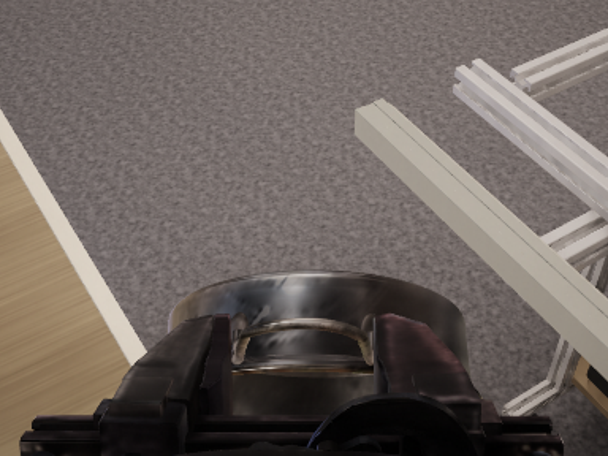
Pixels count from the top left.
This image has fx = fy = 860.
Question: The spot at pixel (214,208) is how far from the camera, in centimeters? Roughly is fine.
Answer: 129 cm.

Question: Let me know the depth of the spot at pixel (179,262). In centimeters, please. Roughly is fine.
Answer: 122 cm.

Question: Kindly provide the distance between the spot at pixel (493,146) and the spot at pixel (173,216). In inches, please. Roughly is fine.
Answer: 20 in.

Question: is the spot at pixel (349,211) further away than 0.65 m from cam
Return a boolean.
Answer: True

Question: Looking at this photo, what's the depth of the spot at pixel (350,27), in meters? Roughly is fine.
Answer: 1.62 m.

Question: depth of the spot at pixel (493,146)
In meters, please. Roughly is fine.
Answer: 1.38 m.

